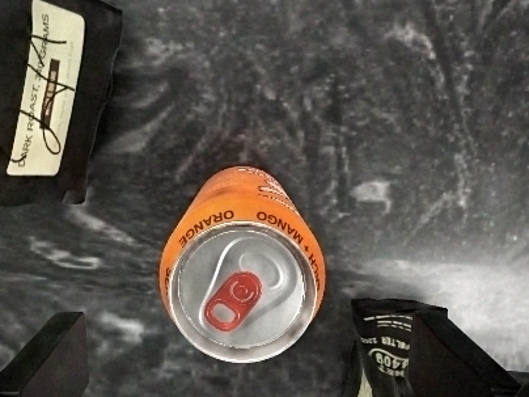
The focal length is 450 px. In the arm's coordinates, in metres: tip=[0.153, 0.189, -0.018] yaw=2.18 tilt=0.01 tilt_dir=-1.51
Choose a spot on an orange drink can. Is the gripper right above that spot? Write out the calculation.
Orange drink can: pixel (216, 291)
Going straight down, the gripper lands at: (246, 284)
Error right in the image: about -0.011 m
Error up in the image: about -0.003 m
Image right, in the arm's axes = (cos(yaw), sin(yaw)) = (cos(2.18), sin(2.18)) = (-0.572, 0.820)
Image up, in the arm's axes = (-sin(yaw), cos(yaw)) = (-0.820, -0.572)
Move = error right * image right + error up * image up = -0.011 * (-0.572, 0.820) + (-0.003) * (-0.820, -0.572) = (0.009, -0.007) m
Target = tip + move = (0.153, 0.189) + (0.009, -0.007) = (0.162, 0.182) m
Distance to move = sqrt(0.009^2 + (-0.007)^2) = 0.011 m
Lined up (within 0.02 m)? 0.011 < 0.02, so yes
